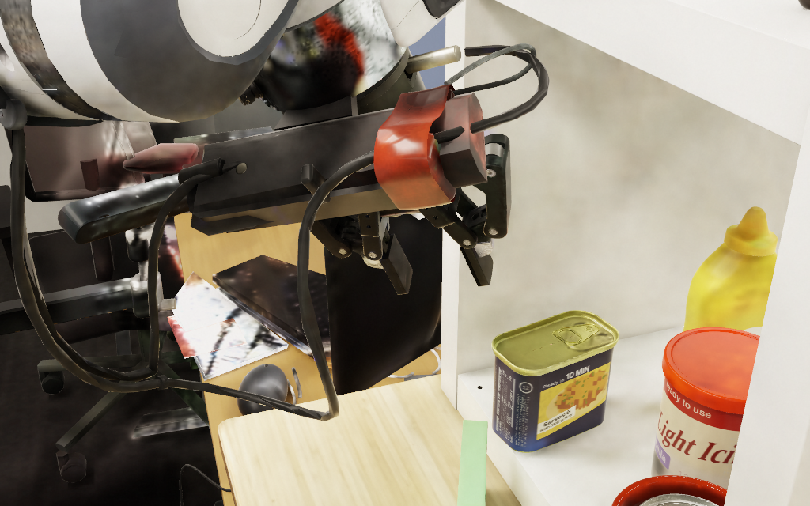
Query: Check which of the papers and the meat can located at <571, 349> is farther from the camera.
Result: the papers
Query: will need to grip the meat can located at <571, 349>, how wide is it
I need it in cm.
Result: ~9.4cm
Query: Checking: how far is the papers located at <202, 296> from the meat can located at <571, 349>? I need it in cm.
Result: ~101.3cm
